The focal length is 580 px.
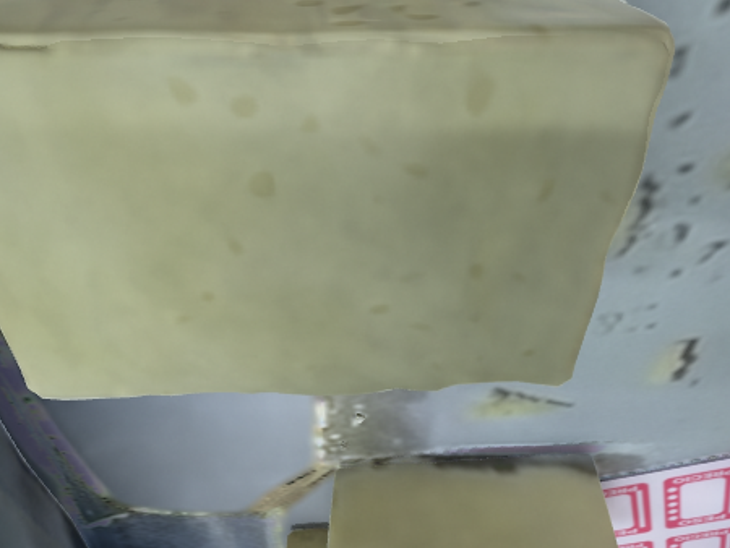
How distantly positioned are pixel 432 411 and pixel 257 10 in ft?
0.527

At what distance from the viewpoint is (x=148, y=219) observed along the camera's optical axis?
0.090 m

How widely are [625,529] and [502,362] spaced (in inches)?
8.14

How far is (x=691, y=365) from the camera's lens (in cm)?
19.3

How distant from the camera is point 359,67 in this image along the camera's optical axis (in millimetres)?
75

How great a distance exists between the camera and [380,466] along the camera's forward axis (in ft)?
0.757

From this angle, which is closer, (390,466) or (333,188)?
(333,188)

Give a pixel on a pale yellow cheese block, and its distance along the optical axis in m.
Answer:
(317, 158), 0.083 m

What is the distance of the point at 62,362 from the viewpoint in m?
0.108

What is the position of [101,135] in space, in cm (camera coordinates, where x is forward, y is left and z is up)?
(8.2, 3.6, 1.9)

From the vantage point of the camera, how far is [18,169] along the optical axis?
0.279 feet

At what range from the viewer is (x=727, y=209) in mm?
153

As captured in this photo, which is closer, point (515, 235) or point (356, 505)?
point (515, 235)

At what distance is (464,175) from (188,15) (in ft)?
0.143

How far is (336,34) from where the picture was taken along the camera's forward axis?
0.074 m

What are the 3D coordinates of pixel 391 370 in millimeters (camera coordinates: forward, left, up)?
(109, -5, -18)

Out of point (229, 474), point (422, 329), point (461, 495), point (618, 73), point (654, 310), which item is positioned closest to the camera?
point (618, 73)

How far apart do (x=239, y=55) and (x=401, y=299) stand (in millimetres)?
46
